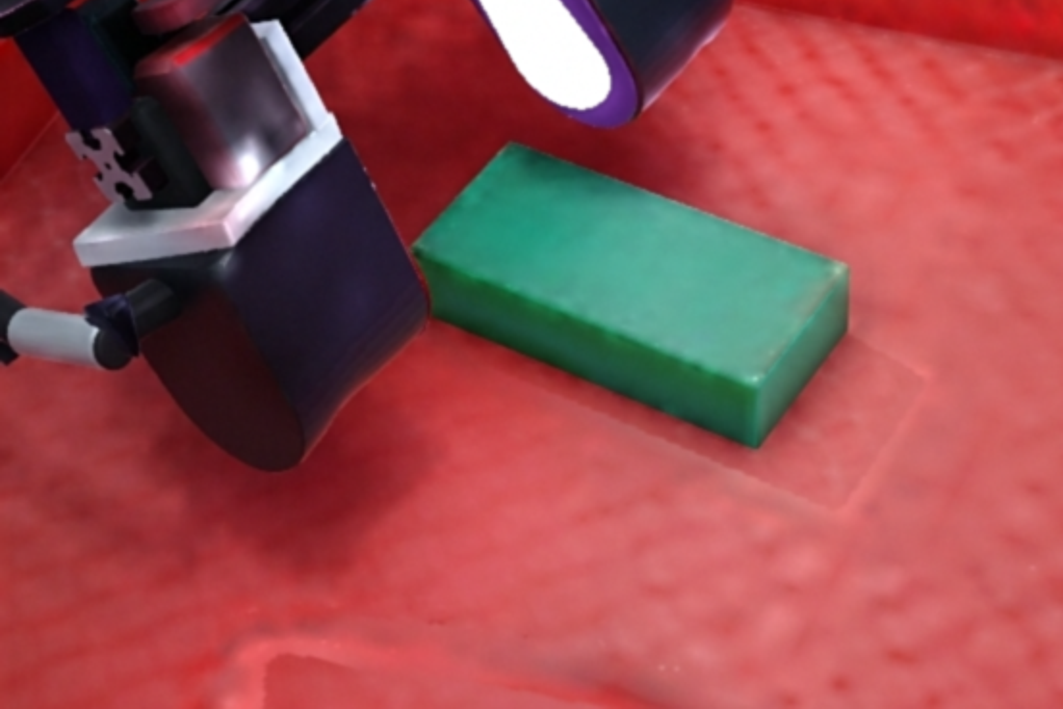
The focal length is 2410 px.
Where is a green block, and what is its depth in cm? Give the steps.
Position in the image: (540, 266)
Endpoints: (441, 213), (822, 365)
Span in pixels = √((822 - 441)² + (365 - 213)²) = 410 px
Real span ≈ 6.3 cm
Distance from the camera = focal length · real span / span in pixels = 2410 · 6.3 / 410 = 37.0 cm
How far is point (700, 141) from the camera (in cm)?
40.0
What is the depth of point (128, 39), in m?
0.29
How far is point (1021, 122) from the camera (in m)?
0.40
